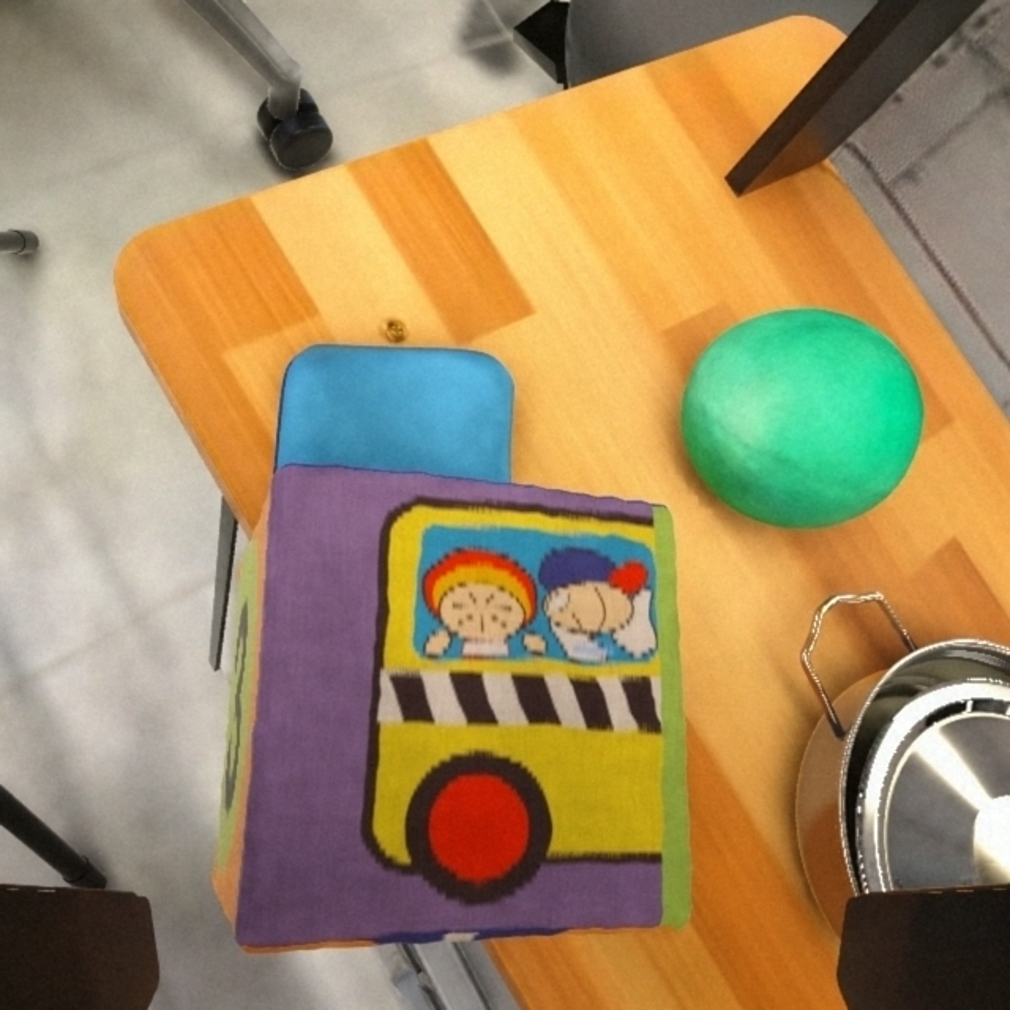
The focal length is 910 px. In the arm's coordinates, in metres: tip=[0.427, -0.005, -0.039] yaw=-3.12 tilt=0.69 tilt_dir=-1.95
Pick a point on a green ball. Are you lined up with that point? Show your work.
Green ball: pixel (753, 403)
Where the gripper would land if lowered straight down: (410, 896)
Offset right in the picture ≈ 0.091 m
Offset up in the picture ≈ 0.110 m
Picture right, in the arm's axes = (cos(yaw), sin(yaw)) = (cos(-3.12), sin(-3.12)) = (-1.000, -0.022)
Picture up, in the arm's axes = (-sin(yaw), cos(yaw)) = (0.022, -1.000)
Move = offset right × picture right + offset up × picture up = 0.091 × (-1.000, -0.022) + 0.110 × (0.022, -1.000) = (-0.089, -0.112) m
New position = tip + move = (0.427, -0.005) + (-0.089, -0.112) = (0.338, -0.117) m
Length of the move = √((-0.089)² + (-0.112)²) = 0.143 m
Lined up (within 0.02 m)? 0.143 ≥ 0.02, so no
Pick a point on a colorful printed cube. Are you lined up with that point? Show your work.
Colorful printed cube: pixel (499, 673)
Where the gripper would land if lowered straight down: (410, 896)
Offset right in the picture ≈ 0.015 m
Offset up in the picture ≈ 0.035 m
Picture right, in the arm's axes = (cos(yaw), sin(yaw)) = (cos(-3.12), sin(-3.12)) = (-1.000, -0.022)
Picture up, in the arm's axes = (-sin(yaw), cos(yaw)) = (0.022, -1.000)
Move = offset right × picture right + offset up × picture up = 0.015 × (-1.000, -0.022) + 0.035 × (0.022, -1.000) = (-0.014, -0.035) m
New position = tip + move = (0.427, -0.005) + (-0.014, -0.035) = (0.413, -0.040) m
Length of the move = √((-0.014)² + (-0.035)²) = 0.038 m
Lined up (within 0.02 m)? 0.038 ≥ 0.02, so no
